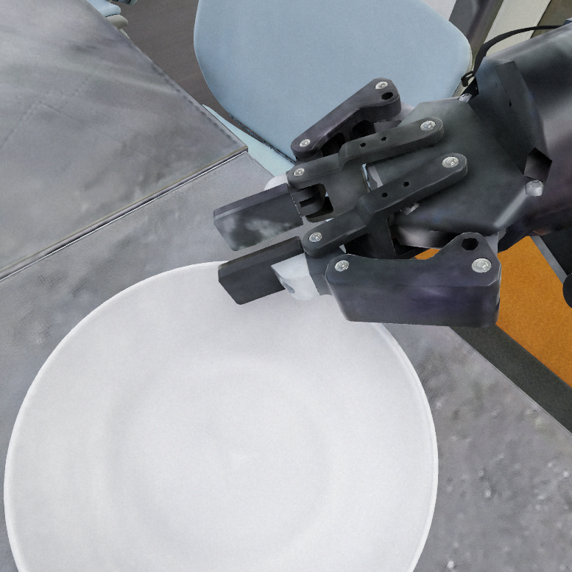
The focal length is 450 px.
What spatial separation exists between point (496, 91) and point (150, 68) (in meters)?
0.335

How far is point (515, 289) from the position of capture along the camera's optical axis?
5.085 ft

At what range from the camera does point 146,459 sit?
0.748ft

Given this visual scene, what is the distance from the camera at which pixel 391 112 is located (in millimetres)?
212

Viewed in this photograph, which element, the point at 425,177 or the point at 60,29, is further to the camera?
the point at 60,29

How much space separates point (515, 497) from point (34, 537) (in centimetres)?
23.8

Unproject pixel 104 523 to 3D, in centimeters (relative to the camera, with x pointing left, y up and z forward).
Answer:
(8.3, -10.9, 20.5)

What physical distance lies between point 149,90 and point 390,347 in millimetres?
314

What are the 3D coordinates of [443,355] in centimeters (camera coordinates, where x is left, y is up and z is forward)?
(-10.3, -4.6, 28.6)

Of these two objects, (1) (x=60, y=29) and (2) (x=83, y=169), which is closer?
(2) (x=83, y=169)

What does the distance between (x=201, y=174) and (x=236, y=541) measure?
25.5 centimetres

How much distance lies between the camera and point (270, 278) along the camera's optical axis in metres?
0.190

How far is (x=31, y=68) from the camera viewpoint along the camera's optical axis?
398 millimetres

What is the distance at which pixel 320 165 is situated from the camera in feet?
0.656

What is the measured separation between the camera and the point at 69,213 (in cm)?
32.0

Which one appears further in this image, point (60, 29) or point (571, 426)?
point (571, 426)

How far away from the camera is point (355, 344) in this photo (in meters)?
0.235
